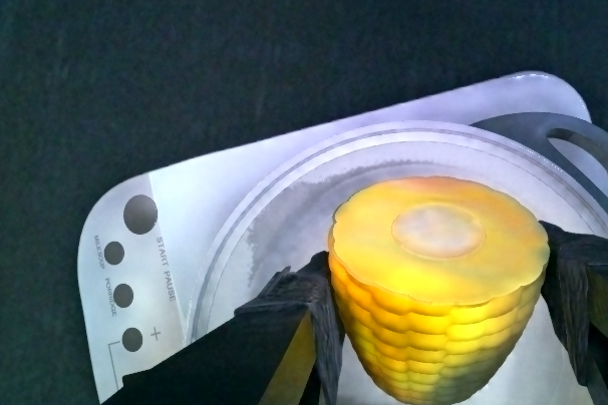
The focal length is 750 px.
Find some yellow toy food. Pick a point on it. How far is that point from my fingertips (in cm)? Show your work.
Where the fingertips would meet: at (434, 248), depth ≈ 14.6 cm
Yellow toy food: at (434, 267), depth ≈ 12.3 cm
Forward = object depth - fingertip depth = 12.3 - 14.6 = -2.3 cm
Right of the fingertips ≈ -0.1 cm
Down from the fingertips ≈ 0.1 cm
Distance = √(forward² + right² + down²) = √((-2.3)² + (-0.1)² + 0.1²) = 2.3 cm
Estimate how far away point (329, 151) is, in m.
0.19
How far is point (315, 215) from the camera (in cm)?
23.7
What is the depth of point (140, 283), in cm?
24.6
